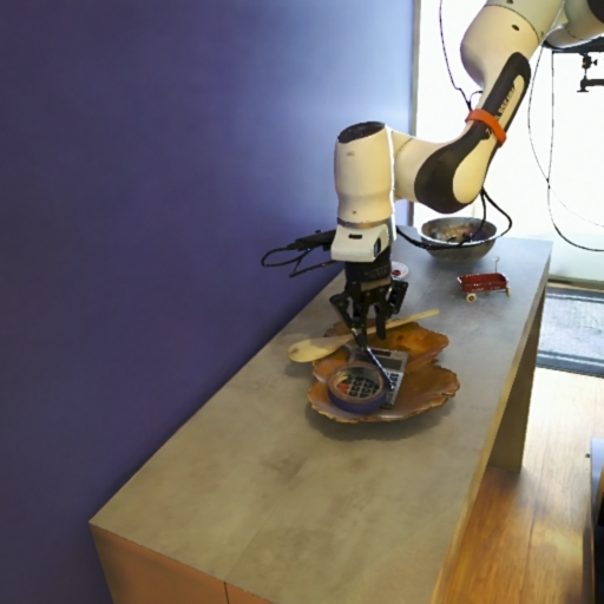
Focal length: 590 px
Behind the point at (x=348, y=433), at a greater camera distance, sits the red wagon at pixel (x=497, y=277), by 0.38 meters.
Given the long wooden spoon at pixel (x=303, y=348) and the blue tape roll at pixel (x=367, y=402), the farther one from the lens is the long wooden spoon.
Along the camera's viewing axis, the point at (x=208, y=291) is 0.96 meters out.
